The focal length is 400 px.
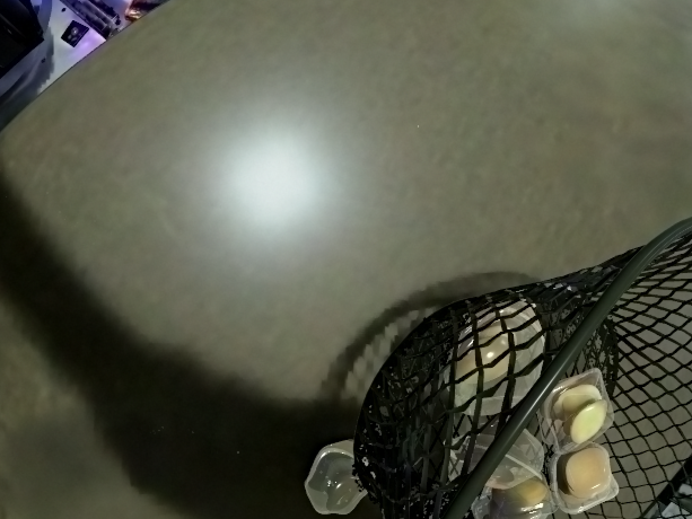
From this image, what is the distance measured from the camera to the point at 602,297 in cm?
6.2

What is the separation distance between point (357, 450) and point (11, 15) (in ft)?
1.305

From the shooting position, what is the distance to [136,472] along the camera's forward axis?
0.208m

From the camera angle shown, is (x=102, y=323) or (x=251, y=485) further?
(x=251, y=485)

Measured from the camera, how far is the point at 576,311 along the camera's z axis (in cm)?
7.0

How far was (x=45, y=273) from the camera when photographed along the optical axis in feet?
0.636

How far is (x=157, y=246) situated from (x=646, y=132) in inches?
15.30

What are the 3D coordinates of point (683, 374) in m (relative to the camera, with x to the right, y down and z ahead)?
(0.352, 0.112, 0.303)

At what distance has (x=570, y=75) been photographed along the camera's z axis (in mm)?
256

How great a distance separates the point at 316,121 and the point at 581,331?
19.5 centimetres

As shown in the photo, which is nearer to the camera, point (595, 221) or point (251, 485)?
point (251, 485)

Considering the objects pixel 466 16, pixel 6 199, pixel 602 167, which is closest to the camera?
pixel 6 199

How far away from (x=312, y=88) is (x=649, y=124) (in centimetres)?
29.6

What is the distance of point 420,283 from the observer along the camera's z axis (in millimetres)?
238

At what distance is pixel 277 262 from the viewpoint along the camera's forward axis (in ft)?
0.726

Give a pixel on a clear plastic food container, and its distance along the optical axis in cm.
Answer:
(581,396), 15.9 cm

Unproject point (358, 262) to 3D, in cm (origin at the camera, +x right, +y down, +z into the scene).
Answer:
(0.7, 0.2, 23.0)

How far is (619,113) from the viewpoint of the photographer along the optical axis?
0.877ft

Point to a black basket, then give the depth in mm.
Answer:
(395,459), 115 mm
